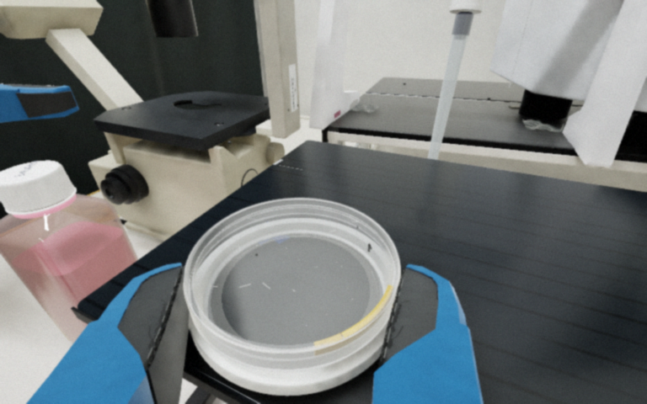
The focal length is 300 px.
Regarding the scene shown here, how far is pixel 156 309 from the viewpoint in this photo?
0.092 m

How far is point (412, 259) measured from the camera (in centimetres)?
16.2

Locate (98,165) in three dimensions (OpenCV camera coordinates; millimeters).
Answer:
(-292, -47, 388)

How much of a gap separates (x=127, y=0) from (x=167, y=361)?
2.444 ft

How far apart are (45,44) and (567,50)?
0.769 m

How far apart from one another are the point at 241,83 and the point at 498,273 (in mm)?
869

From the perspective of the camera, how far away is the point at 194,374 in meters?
0.112

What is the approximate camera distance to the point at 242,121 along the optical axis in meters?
0.330

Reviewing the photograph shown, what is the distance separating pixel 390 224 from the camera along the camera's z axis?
0.621ft

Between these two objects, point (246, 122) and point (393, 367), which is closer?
point (393, 367)

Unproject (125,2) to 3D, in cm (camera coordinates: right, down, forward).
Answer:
(-38.4, -38.7, 58.2)

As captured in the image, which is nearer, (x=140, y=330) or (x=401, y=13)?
(x=140, y=330)

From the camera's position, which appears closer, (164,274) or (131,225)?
(164,274)

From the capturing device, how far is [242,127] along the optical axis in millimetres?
332

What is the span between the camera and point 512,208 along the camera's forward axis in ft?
0.668

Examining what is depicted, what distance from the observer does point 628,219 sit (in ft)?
0.629

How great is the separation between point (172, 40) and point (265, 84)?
28.5cm
